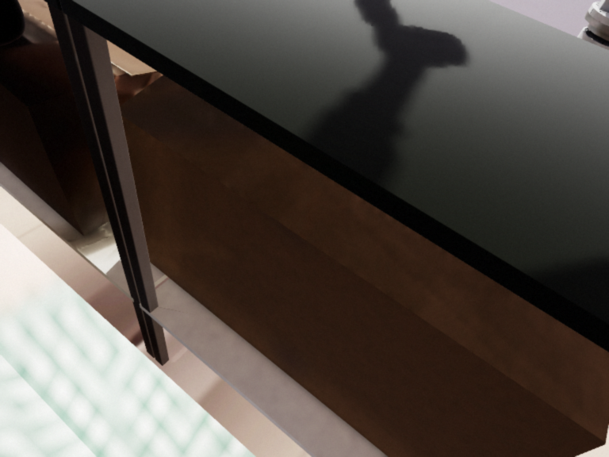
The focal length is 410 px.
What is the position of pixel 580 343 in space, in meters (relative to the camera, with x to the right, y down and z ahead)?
(0.383, 0.160, 0.573)

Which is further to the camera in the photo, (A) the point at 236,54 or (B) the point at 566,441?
(B) the point at 566,441

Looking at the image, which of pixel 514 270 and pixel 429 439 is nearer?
pixel 514 270

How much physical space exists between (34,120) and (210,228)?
41.7 cm

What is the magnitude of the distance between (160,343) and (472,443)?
0.77 m

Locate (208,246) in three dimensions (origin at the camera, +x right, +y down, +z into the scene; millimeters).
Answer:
(-185, 35, 799)

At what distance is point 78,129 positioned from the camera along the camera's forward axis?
0.89m

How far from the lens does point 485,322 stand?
570 mm

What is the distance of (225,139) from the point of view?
72.8 cm

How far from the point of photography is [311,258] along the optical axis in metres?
0.63

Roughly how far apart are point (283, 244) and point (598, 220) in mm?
419

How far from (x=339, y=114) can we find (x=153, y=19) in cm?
22.8

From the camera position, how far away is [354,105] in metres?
0.39

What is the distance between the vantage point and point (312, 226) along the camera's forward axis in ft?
2.08

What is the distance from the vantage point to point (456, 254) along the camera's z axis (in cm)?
31.3

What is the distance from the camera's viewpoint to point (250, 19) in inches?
18.41

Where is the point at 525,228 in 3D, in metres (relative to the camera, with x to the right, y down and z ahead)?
(0.170, 0.000, 0.317)

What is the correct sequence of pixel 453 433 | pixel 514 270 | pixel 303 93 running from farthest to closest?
pixel 453 433 > pixel 303 93 > pixel 514 270

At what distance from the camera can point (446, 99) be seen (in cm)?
42.5

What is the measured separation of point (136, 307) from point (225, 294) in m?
0.26

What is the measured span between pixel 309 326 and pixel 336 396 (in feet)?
0.60

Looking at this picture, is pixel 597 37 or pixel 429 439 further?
pixel 597 37

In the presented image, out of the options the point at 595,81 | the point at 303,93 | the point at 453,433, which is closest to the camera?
the point at 303,93
